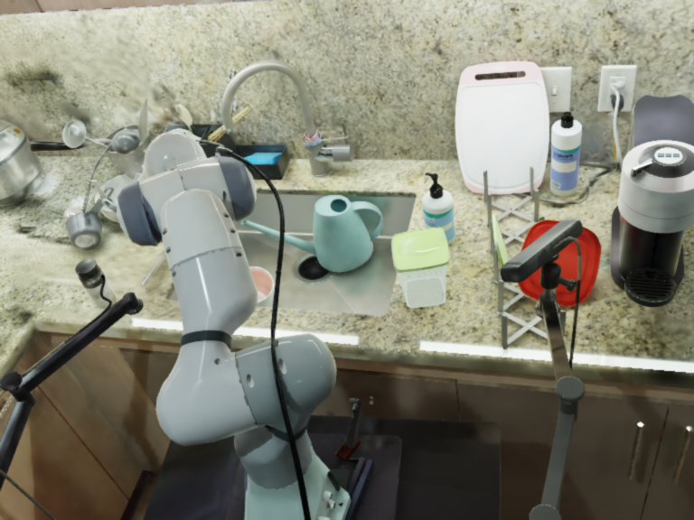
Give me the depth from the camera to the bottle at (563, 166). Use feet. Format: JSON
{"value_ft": 5.3}

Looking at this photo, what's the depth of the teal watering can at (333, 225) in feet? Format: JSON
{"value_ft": 5.7}

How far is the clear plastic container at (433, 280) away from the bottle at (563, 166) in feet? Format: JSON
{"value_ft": 1.4}

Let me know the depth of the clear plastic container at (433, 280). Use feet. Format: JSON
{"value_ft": 4.7}

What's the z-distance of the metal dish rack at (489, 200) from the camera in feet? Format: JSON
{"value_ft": 5.2}

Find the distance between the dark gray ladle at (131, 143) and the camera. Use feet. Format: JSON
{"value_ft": 5.7}

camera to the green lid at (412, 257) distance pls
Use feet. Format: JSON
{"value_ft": 4.7}

